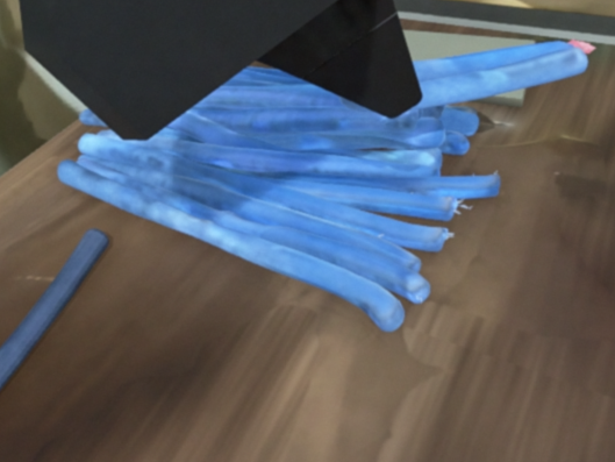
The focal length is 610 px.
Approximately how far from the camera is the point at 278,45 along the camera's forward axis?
148mm

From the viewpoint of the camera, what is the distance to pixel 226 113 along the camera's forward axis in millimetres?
254

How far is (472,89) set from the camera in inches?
7.28

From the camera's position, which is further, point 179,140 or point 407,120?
point 179,140

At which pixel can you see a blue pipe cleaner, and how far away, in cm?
(452, 187), 22.9 cm

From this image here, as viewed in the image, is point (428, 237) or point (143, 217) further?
point (143, 217)

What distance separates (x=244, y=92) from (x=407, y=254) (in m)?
0.103

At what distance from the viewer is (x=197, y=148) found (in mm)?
247

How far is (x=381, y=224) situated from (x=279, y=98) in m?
0.074

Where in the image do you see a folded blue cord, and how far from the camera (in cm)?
[449, 71], 19.3 cm

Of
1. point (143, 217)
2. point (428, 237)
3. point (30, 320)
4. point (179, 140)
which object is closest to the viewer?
point (30, 320)

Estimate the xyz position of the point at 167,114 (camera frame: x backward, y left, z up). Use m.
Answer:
(-0.082, 0.019, 0.016)

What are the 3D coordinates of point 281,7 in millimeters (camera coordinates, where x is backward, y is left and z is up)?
(-75, 3, 27)

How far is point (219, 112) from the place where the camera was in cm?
25.6

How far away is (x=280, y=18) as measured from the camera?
0.075 m

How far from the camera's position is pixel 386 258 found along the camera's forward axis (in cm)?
20.0

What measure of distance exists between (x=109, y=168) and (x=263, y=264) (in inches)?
3.34

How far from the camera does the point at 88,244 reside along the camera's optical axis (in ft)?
0.687
